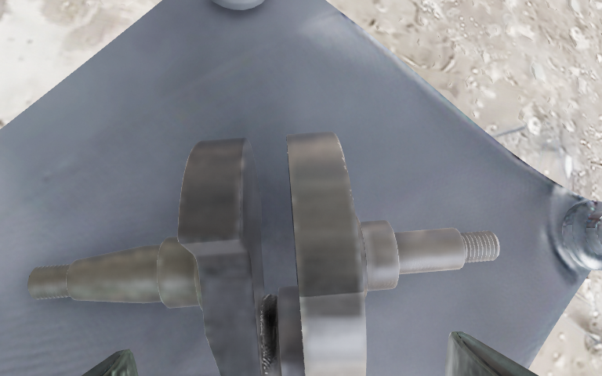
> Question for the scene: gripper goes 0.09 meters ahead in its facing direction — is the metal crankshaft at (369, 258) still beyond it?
no
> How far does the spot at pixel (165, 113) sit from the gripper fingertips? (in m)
0.141 meters
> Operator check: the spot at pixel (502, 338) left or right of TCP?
right
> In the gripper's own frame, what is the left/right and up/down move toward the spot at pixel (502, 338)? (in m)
0.110 meters right, then 0.073 meters down
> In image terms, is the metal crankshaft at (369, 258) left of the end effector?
no
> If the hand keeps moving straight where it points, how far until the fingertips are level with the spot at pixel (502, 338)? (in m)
0.088 meters
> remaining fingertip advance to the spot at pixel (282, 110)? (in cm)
14.0 centimeters
